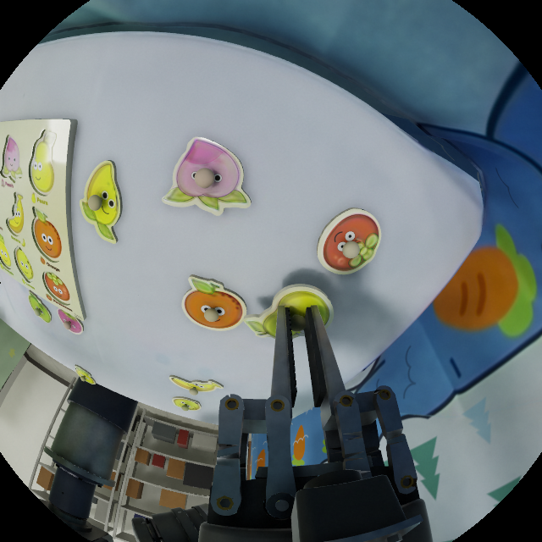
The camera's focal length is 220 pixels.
### Can you see whether point (327, 417) or point (432, 456) is farther from the camera?
It would be point (432, 456).

### Give me the depth of point (113, 262). Report lengths in inches.
Roughly 6.6 inches.

### From where the camera sits, does point (80, 387) lie nearer than point (167, 316)? Write 1 for yes and 0 for no.
0

### Give me the depth of point (450, 104). Report lengths in inches.
Depth: 2.9 inches.

### Estimate the distance between the camera and point (53, 201). Report lengths in inches.
Point (53, 201) sits about 5.0 inches away.

### What distance is there between point (53, 201) and point (432, 456)? Report lengths in inches.
approx 17.0 inches

### Kindly provide the distance between point (327, 417) and point (80, 387). Report lengths in inches.
They're about 22.6 inches apart.

